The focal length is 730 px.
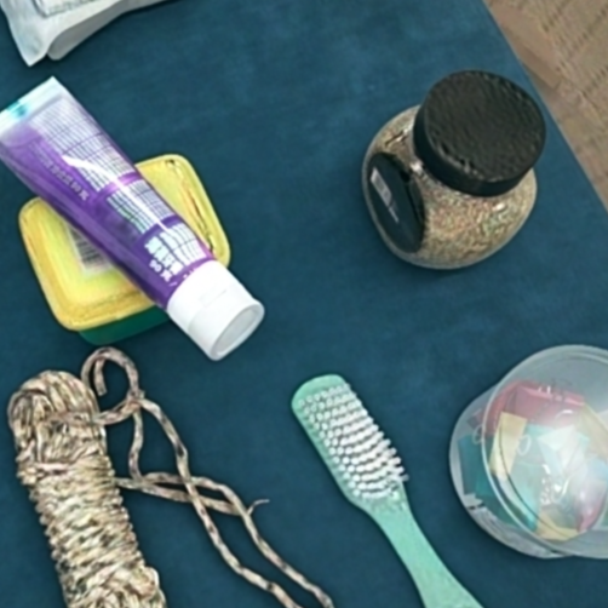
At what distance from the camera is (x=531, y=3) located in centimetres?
129.7

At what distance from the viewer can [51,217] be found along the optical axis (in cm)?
34.8

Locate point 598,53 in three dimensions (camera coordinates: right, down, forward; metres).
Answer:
(0.494, -0.420, 1.266)

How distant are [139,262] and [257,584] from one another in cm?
17.6

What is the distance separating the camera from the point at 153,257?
31.8cm

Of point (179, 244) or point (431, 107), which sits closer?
point (179, 244)

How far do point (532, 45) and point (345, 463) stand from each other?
3.846 ft

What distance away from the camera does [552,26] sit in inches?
51.00

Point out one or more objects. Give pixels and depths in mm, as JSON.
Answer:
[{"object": "purple toothpaste tube", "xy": [139, 214], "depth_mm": 326}, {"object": "beige braided rope", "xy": [69, 435], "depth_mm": 354}, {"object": "green brush", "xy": [346, 429], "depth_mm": 400}]

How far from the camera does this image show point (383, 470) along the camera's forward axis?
39.3 cm

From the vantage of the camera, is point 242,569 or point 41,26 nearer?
point 242,569

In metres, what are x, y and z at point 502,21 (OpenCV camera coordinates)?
(0.359, -0.514, 1.363)

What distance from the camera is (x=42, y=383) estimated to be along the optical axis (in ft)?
1.195

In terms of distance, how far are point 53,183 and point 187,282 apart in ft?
0.273

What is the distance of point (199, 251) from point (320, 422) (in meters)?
0.135

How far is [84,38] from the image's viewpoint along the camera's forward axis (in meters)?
0.461

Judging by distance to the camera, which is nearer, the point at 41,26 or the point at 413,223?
the point at 413,223

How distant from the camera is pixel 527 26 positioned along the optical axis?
52.43 inches
